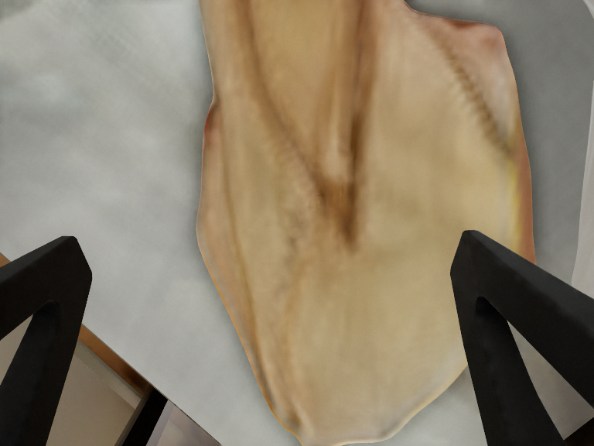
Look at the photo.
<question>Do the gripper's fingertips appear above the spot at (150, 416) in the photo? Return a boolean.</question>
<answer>True.</answer>
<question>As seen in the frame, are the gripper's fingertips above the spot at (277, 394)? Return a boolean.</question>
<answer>True.</answer>
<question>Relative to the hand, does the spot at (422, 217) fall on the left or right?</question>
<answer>Right.</answer>
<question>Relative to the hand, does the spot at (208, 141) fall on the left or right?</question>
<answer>Left.</answer>
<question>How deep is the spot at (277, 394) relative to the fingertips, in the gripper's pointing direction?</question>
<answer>I'd say 13 mm.</answer>
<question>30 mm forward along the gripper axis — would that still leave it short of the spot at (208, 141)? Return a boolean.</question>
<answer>true</answer>
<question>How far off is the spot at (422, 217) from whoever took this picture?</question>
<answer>139 mm.</answer>
